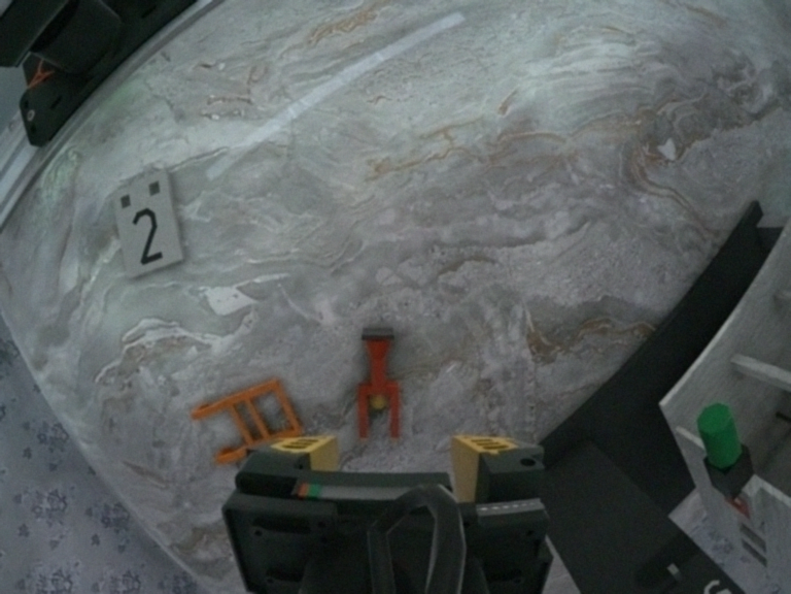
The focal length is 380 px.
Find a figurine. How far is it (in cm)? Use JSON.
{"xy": [382, 339], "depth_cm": 23.1}
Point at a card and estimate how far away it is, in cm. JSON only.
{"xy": [158, 218], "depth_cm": 22.8}
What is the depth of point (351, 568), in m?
0.08
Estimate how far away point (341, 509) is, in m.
0.10
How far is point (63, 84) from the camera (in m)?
0.20
